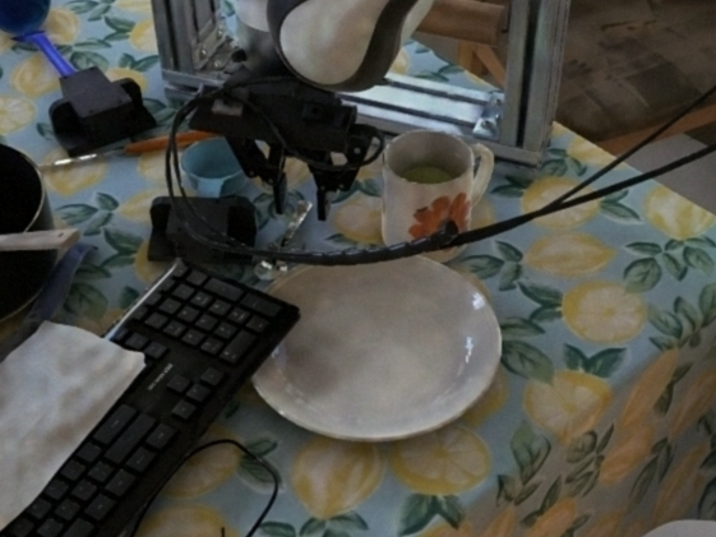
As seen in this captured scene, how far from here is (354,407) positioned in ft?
3.121

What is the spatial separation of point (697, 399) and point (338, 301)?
37.0cm

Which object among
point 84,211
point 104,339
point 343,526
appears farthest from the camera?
point 84,211

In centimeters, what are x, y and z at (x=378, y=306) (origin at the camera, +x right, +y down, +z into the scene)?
(1.8, 3.4, 103.5)

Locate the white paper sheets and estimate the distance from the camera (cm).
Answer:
(38,431), 89.3 cm

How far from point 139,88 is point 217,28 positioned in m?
0.108

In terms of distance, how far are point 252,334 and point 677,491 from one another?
530mm

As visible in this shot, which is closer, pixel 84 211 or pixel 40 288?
pixel 40 288

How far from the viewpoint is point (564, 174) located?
1.180 m

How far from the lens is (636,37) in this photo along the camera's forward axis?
1.894 meters

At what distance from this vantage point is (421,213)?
1.039 m

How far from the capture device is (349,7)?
2.577ft

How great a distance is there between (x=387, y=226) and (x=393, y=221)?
1.7 cm

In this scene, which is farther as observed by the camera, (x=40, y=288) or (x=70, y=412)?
(x=40, y=288)

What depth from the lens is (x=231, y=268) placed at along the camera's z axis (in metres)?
1.087

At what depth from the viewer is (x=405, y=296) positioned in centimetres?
104.0

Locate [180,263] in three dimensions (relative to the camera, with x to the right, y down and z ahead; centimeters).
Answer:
(-15.9, -0.5, 103.2)

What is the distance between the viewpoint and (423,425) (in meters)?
0.918
